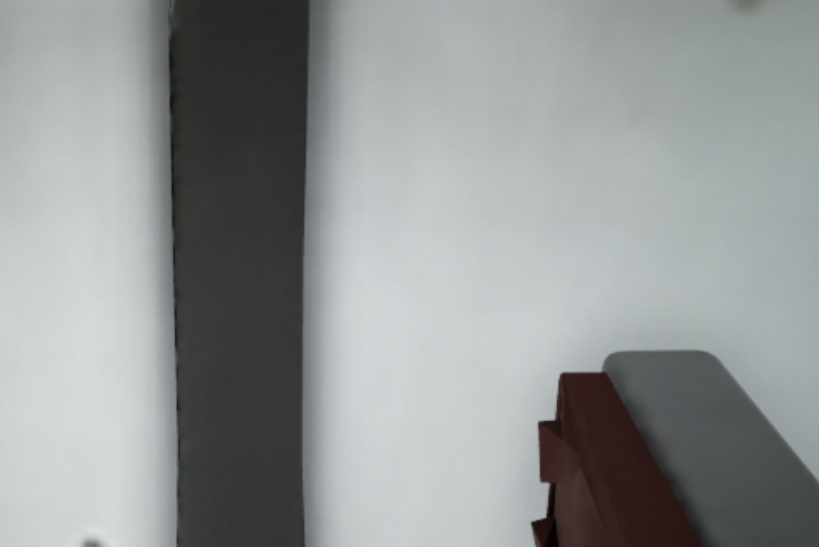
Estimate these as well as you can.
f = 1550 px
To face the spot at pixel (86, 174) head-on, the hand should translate 0.4 in to the left and 0.3 in up.
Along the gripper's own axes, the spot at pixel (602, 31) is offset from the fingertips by 0.9 in to the right, 0.7 in up and 1.3 in forward.
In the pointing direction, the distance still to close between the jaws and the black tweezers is 1.1 in.
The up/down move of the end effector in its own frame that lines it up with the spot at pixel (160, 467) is 0.5 in down.
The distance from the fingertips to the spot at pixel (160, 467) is 1.4 in.
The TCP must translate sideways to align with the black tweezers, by 0.1 in to the right.
